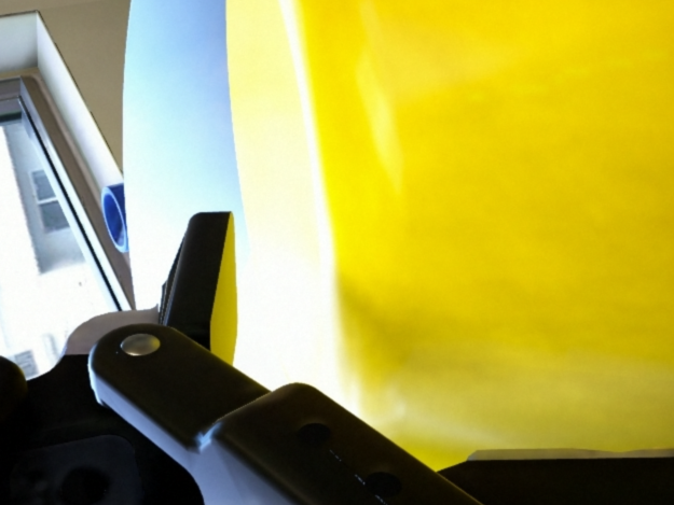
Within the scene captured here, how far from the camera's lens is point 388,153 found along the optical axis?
14.1 cm

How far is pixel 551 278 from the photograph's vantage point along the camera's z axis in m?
0.14

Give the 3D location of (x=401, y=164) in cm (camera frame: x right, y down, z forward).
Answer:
(1.0, -1.3, 14.0)

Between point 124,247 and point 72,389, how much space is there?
4.068 feet

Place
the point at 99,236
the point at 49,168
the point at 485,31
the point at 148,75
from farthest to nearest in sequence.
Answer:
the point at 49,168 > the point at 99,236 > the point at 148,75 > the point at 485,31

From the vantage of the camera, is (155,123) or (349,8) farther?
(155,123)

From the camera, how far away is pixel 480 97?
137 millimetres

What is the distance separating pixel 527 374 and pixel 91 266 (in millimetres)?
1404

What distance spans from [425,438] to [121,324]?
0.215 ft

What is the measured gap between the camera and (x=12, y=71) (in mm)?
1570

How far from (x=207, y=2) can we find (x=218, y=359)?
1.128ft

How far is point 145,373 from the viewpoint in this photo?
0.342ft

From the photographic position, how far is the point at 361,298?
15.0 cm

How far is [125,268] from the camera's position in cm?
138.7

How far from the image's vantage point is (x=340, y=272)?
152mm

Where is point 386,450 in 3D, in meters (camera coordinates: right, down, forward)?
(0.004, 0.018, 0.086)

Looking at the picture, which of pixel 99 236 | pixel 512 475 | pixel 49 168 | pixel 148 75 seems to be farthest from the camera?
pixel 49 168

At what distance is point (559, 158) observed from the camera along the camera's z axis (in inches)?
5.36

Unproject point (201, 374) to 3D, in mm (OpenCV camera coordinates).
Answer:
(-15, 13, 104)

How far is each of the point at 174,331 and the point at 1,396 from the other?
2.0 centimetres

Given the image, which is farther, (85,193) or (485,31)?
(85,193)

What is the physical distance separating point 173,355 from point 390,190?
0.157 ft

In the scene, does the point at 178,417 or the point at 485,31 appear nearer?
the point at 178,417
